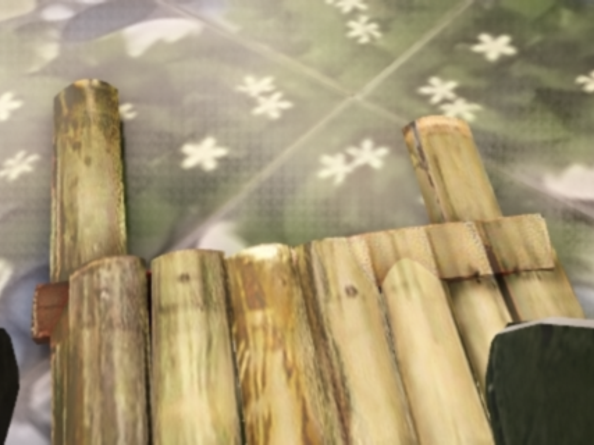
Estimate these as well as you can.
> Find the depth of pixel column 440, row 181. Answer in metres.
0.38
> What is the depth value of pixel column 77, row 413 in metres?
0.30
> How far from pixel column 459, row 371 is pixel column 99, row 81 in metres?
0.24
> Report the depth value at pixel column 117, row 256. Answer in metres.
0.34
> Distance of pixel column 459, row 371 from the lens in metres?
0.30
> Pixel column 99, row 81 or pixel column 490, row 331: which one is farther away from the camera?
pixel column 99, row 81
